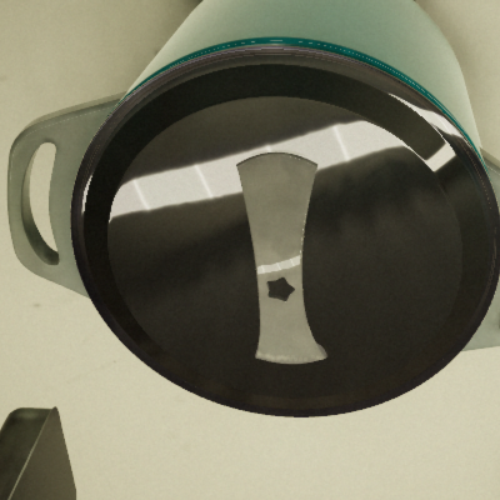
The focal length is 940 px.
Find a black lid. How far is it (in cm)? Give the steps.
Pixel: (306, 199)
Endpoints: (80, 162), (492, 300)
Span in pixels = sqrt((492 - 80)^2 + (300 - 162)^2) = 434 px
True span ≈ 11.3 cm
Distance from the camera = focal length * true span / span in pixels = 940 * 11.3 / 434 = 24.5 cm
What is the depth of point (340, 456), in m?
0.405
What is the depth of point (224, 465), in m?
0.409
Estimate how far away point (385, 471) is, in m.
0.410
